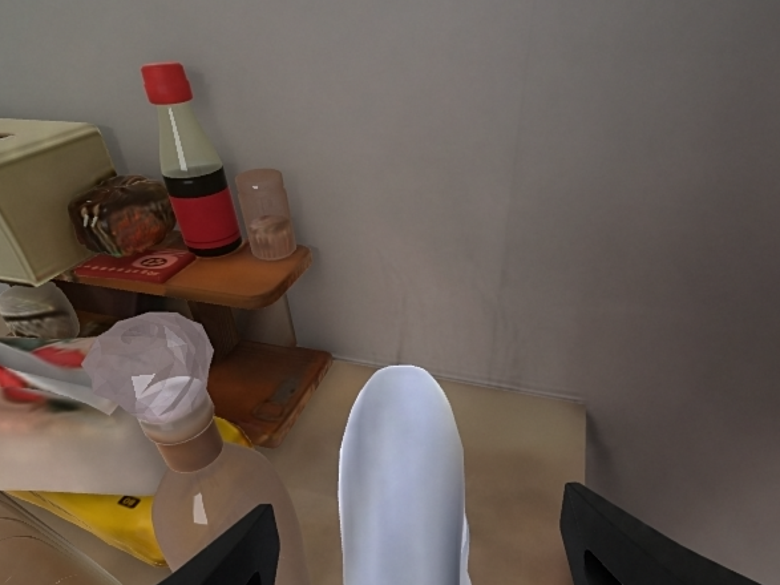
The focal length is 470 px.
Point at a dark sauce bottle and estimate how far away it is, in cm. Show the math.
Pixel: (182, 140)
Endpoints: (166, 188), (224, 169)
Span in the image = √((224 − 166)² + (188 − 169)²) = 61 px
Real span ≈ 5.2 cm
Distance = focal length × real span / span in the image = 470 × 5.2 / 61 = 40.1 cm
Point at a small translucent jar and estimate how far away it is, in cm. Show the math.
Pixel: (266, 214)
Endpoints: (244, 219), (289, 208)
Span in the image = √((289 − 244)² + (219 − 208)²) = 46 px
Real span ≈ 4.0 cm
Distance = focal length × real span / span in the image = 470 × 4.0 / 46 = 40.9 cm
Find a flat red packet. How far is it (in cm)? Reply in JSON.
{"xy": [162, 267], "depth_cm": 41.0}
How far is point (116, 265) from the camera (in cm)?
41.9
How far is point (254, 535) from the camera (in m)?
0.10
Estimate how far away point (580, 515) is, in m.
0.10
